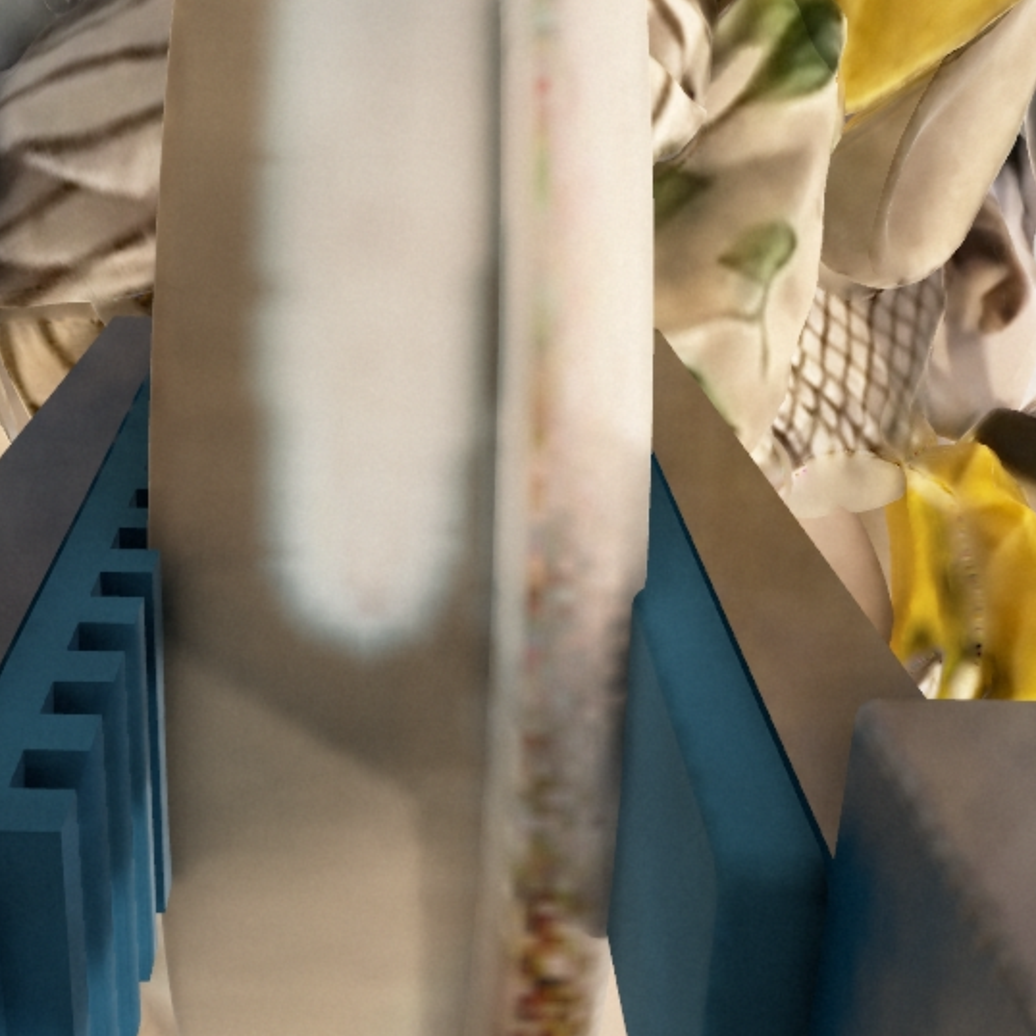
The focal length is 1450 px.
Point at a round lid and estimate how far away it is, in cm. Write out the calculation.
Pixel: (497, 162)
Edge pixels: (150, 396), (652, 396)
Span in the image = 652 - 150 = 502 px
True span: about 2.0 cm
Depth = focal length * true span / span in the image = 1450 * 2.0 / 502 = 5.8 cm
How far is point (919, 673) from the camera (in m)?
0.444
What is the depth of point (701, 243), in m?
0.254
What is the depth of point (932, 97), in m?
0.336
